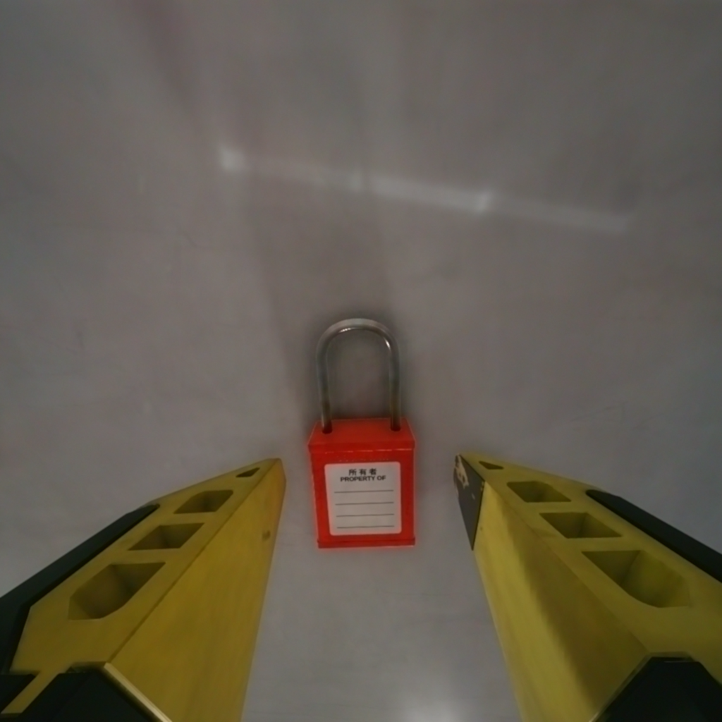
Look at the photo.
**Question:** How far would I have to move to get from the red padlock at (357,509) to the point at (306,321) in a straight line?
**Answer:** It's about 2.9in.

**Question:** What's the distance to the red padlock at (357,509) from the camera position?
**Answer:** Around 3.8in.

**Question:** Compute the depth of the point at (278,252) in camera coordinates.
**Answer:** It's roughly 3.8in from the lens.

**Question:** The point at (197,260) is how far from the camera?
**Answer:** Roughly 3.8in.

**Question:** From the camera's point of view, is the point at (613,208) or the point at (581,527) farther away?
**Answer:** The point at (613,208) is the more distant one.

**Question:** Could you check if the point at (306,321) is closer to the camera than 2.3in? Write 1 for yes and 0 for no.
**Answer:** 0

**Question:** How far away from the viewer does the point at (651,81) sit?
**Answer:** Depth: 3.3in.

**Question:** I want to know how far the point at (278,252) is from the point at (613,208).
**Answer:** Around 4.8in, point to point.

